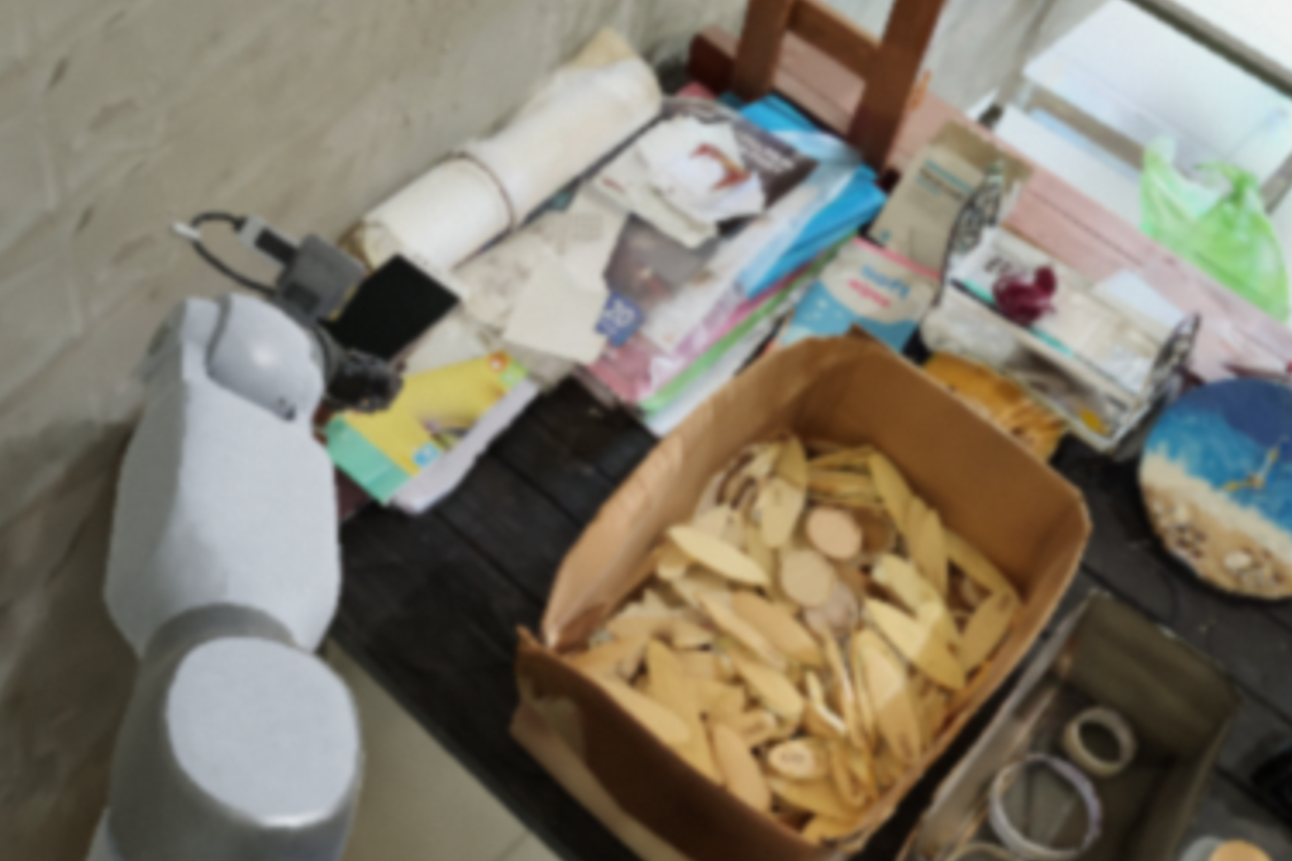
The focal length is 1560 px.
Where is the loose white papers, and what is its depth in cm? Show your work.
Location: (577, 277)
Endpoints: (540, 258), (609, 292)
Span in the image = √((609 − 540)² + (292 − 258)²) = 77 px
Actual span ≈ 7.6 cm
Distance = focal length × actual span / span in the image = 1560 × 7.6 / 77 = 154.0 cm
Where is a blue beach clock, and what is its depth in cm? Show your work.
Location: (1290, 490)
Endpoints: (1257, 378), (1257, 595)
Span in the image = 595 − 378 = 217 px
Actual span ≈ 20.2 cm
Distance = focal length × actual span / span in the image = 1560 × 20.2 / 217 = 145.2 cm
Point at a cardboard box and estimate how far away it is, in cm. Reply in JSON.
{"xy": [646, 793], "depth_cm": 102.8}
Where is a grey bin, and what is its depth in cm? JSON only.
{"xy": [1166, 697], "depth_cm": 123.6}
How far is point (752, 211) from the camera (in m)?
1.508
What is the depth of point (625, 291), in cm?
145.3
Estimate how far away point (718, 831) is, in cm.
101.0
